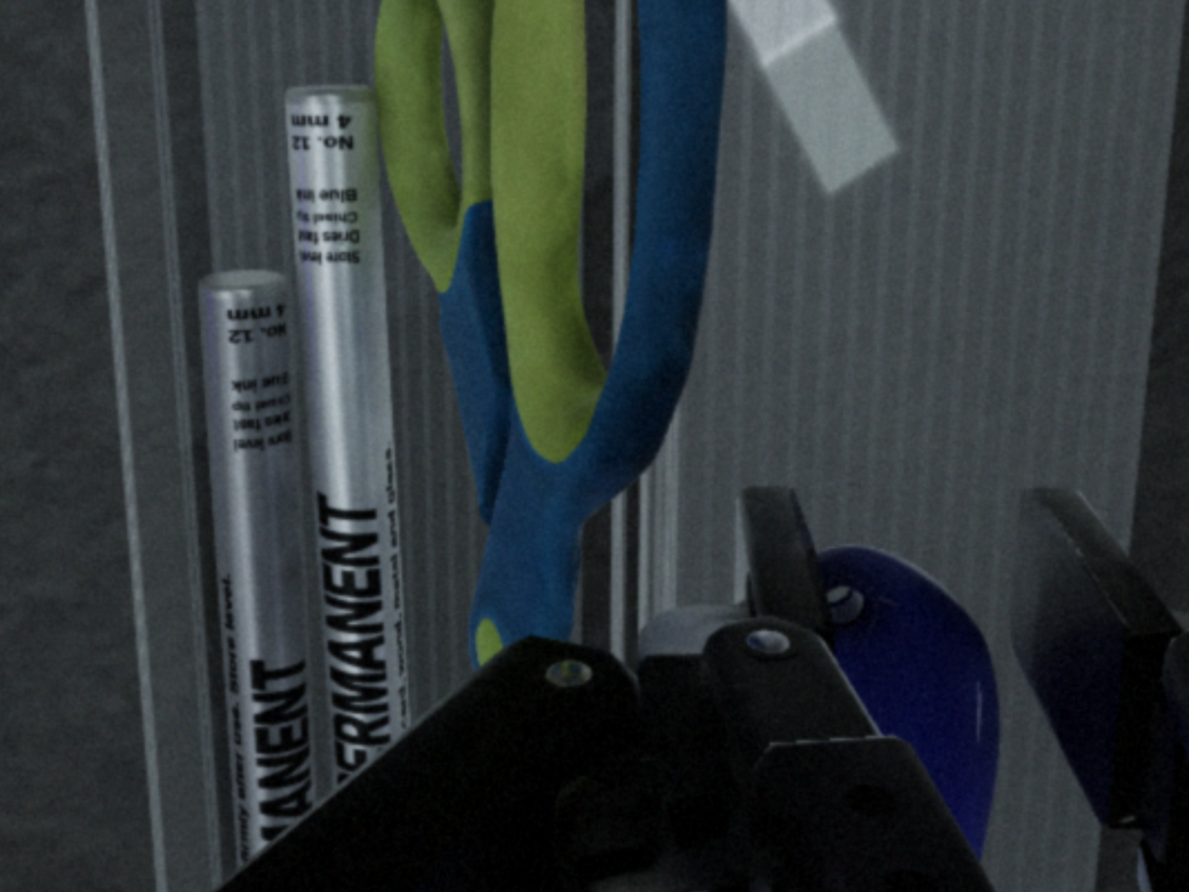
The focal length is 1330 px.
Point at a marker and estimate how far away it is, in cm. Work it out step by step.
Location: (239, 369)
Edge pixels: (216, 570), (300, 565)
Span in the image = √((300 - 216)² + (570 - 565)²) = 84 px
Real span ≈ 1.2 cm
Distance from the camera = focal length × real span / span in the image = 1330 × 1.2 / 84 = 19.0 cm
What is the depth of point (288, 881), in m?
0.090
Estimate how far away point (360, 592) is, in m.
0.201
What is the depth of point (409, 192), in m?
0.189
